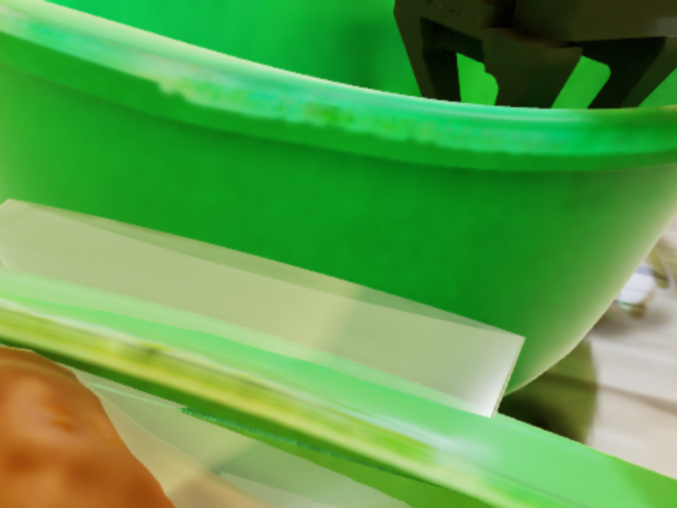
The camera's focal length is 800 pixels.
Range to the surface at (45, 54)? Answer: around 195 millimetres
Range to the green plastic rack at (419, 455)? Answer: around 133 millimetres
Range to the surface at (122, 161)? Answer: around 227 millimetres
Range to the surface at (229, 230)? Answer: around 229 millimetres
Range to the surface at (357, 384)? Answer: around 149 millimetres
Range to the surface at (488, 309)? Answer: around 252 millimetres
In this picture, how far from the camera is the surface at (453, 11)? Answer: around 247 millimetres
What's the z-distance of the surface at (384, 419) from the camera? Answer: around 139 millimetres
